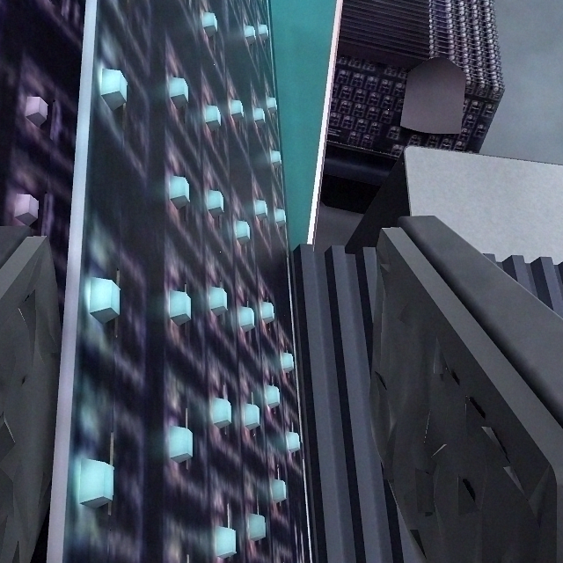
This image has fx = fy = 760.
[request] How far should the jaws open to grab the paper slip in mm? Tell me briefly.
[reply] I'd estimate 76 millimeters.
[request] Checking: how far is the paper slip from my camera right now in mm? Tell me briefly.
[reply] 962 millimeters from the camera.
